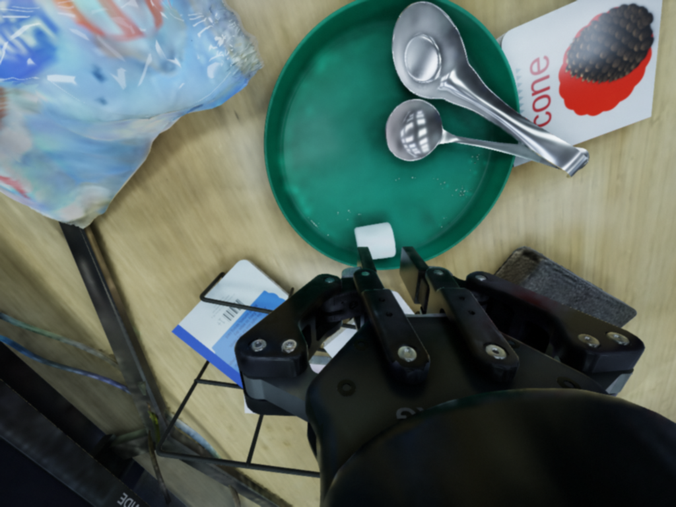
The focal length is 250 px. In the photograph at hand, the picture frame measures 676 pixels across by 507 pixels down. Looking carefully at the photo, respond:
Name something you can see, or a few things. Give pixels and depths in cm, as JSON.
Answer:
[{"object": "round steel spoon", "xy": [409, 130], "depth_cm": 19.1}, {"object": "silver utensil", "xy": [441, 61], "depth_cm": 17.4}, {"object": "black wire basket", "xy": [245, 464], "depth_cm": 18.6}]

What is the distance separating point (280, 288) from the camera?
234 mm

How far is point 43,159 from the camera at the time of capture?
14.5 cm

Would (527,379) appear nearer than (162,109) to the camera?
Yes

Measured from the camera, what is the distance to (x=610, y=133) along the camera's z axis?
0.657ft

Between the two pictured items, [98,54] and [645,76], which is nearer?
[98,54]

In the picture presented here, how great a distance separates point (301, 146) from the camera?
19.6cm

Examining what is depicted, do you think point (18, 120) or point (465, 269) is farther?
point (465, 269)

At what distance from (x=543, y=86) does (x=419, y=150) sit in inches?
3.58

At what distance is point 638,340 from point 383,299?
81 millimetres

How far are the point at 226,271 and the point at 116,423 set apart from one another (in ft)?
0.945

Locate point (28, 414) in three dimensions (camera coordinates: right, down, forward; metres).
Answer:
(-0.263, 0.136, 0.212)

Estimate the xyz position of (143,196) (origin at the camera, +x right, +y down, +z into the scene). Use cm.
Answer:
(-16.7, -4.9, 21.4)

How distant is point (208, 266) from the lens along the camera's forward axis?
24.1 cm

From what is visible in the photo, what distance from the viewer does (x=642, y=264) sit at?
0.247 metres

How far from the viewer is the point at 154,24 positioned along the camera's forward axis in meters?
0.116

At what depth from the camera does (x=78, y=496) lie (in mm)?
231

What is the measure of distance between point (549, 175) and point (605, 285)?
0.144 meters
